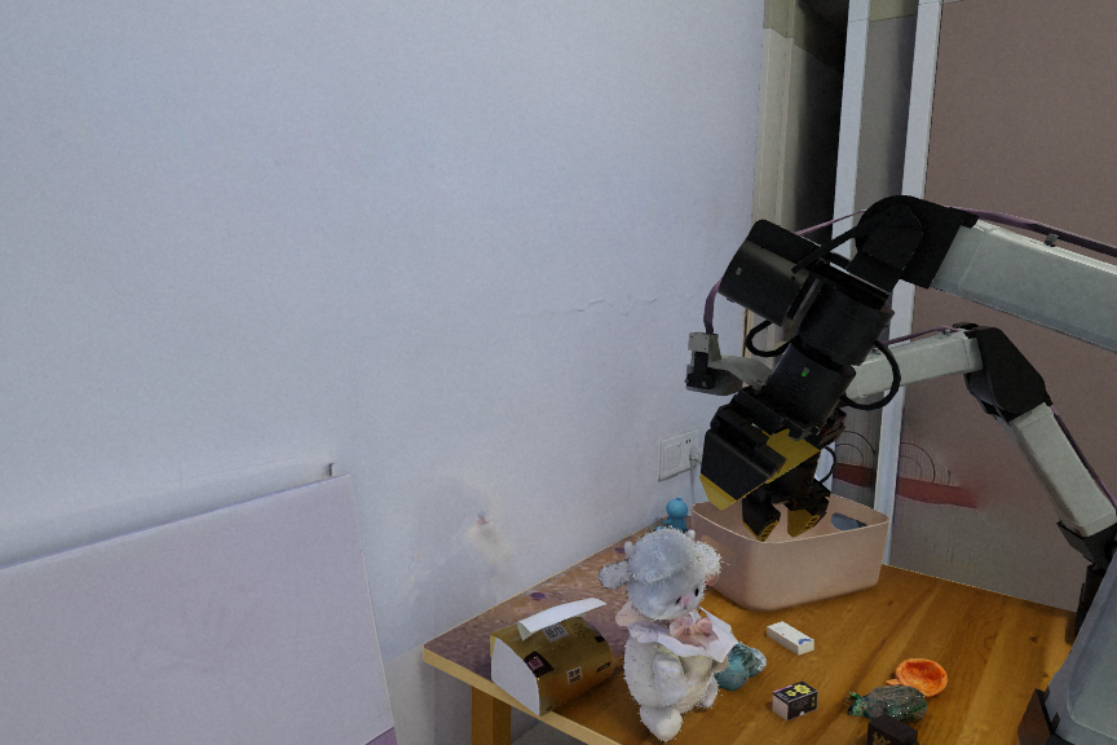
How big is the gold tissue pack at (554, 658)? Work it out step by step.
True span ≈ 14.1 cm
Opposite edges: (495, 683), (603, 638)
Apparent span = √((603 - 495)² + (683 - 638)²) = 117 px
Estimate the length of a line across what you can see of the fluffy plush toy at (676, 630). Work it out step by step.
True span ≈ 20.4 cm
Opposite edges: (649, 531), (697, 708)
Apparent span = √((697 - 649)² + (708 - 531)²) = 183 px
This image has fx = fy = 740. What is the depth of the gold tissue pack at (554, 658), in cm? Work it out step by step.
Distance from the camera = focal length · true span / apparent span = 740 · 14.1 / 117 = 89.2 cm
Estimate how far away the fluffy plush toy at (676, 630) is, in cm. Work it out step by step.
Distance from the camera = focal length · true span / apparent span = 740 · 20.4 / 183 = 82.5 cm
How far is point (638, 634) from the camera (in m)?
0.779
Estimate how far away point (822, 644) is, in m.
0.997
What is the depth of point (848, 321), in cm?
56.6
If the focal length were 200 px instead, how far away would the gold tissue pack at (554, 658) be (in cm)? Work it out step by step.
Distance from the camera = focal length · true span / apparent span = 200 · 14.1 / 117 = 24.1 cm
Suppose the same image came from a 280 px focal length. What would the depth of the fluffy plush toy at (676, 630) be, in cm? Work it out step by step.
Distance from the camera = focal length · true span / apparent span = 280 · 20.4 / 183 = 31.2 cm
